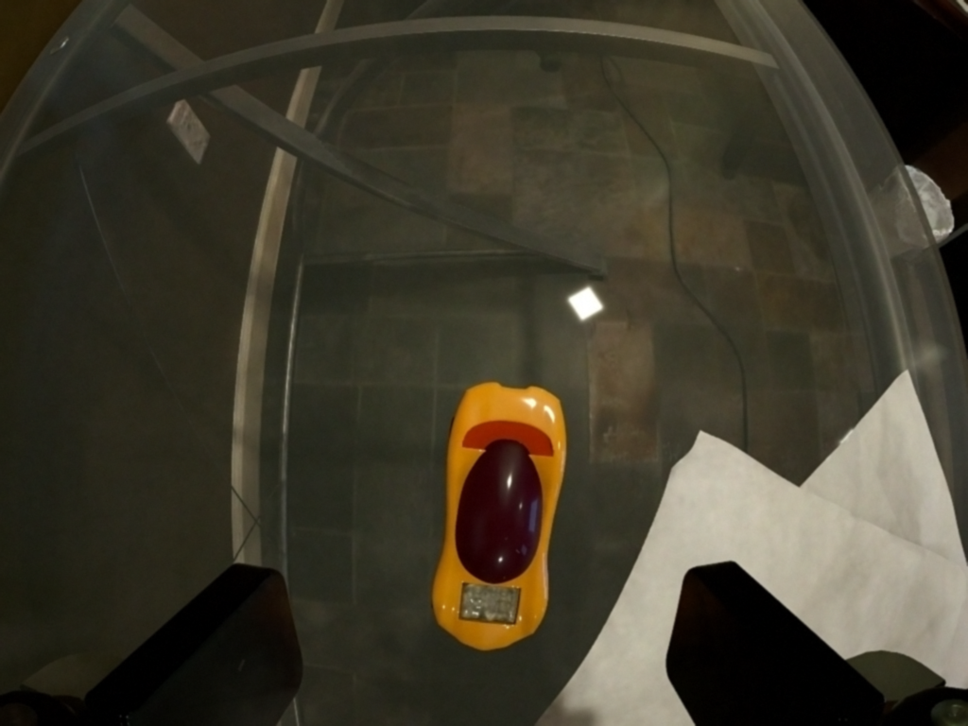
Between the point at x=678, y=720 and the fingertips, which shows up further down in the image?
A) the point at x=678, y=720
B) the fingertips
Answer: A
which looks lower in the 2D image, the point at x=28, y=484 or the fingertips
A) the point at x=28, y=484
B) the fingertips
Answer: B
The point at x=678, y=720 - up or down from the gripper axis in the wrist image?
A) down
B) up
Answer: A
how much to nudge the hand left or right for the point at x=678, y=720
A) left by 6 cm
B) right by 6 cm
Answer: B
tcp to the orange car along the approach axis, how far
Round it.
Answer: 4 cm
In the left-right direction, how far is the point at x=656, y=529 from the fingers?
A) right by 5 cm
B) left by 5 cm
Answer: A
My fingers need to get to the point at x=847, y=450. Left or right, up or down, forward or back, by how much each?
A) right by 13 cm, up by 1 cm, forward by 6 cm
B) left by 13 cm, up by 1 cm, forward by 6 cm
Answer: A
